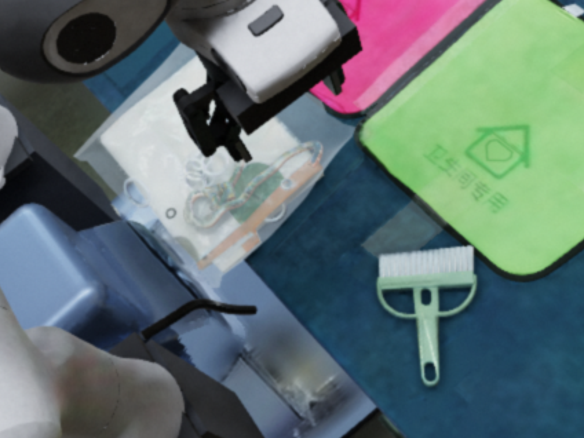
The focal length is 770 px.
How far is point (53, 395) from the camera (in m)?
0.610
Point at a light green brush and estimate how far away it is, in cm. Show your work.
Position in the image: (453, 274)
Edge pixels: (423, 250), (436, 385)
Size in the image = sqrt((436 - 423)**2 + (385 - 250)**2) = 136 px
Actual size ~ 15.3 cm
Distance from the camera = focal length * actual size / size in the image = 770 * 15.3 / 136 = 86.6 cm
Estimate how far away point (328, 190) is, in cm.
95.3
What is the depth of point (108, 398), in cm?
76.6
